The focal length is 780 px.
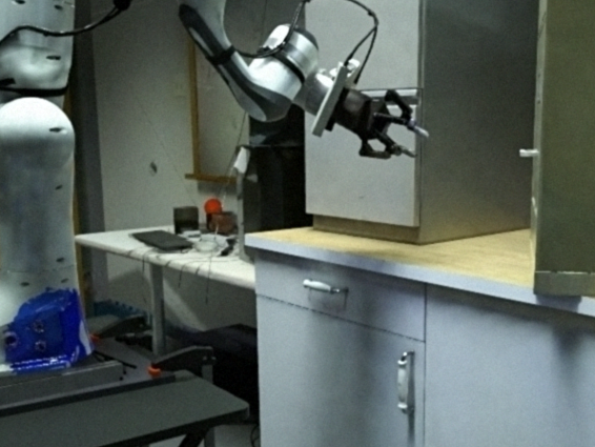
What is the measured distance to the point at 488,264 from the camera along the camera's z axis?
1519 millimetres

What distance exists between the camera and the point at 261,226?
2519 millimetres

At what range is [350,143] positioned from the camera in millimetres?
1883

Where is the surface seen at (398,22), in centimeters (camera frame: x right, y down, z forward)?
(22.4, -44.0, 173.6)

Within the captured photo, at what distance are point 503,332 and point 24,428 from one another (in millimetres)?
808

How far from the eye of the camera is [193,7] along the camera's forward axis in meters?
1.31

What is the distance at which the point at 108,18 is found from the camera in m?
1.07

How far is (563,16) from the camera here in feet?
3.86

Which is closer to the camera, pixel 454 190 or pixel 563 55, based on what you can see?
pixel 563 55

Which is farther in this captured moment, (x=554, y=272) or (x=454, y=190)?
(x=454, y=190)

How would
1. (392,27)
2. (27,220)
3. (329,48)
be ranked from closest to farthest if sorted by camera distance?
(27,220) → (392,27) → (329,48)

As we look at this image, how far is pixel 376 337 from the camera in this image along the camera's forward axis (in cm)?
166.1

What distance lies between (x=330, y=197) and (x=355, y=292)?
13.30 inches

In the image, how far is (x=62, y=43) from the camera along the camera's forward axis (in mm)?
1165

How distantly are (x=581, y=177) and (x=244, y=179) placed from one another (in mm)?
1526

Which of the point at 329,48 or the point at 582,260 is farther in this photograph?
the point at 329,48

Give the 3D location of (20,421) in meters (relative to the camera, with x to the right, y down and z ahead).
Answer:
(-0.371, 0.266, 1.065)

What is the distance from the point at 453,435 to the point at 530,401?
215 millimetres

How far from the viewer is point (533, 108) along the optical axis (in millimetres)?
1994

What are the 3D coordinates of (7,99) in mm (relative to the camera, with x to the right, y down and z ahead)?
(-421, -180, 1190)

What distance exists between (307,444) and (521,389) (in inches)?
27.93

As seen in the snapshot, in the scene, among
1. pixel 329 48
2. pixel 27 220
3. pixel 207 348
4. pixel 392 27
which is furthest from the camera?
pixel 329 48

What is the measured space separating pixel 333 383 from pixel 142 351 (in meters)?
0.56
